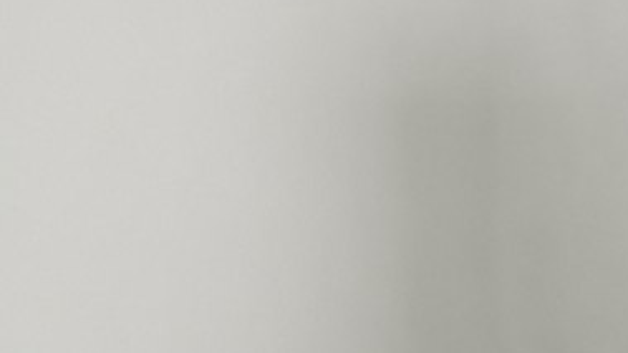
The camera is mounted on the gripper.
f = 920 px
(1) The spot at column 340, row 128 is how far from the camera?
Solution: 4.0 in
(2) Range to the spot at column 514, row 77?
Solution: 4.0 in
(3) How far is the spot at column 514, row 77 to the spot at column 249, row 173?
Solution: 1.2 in
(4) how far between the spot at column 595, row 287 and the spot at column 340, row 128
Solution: 1.3 in
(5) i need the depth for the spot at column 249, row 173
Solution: 4.0 in
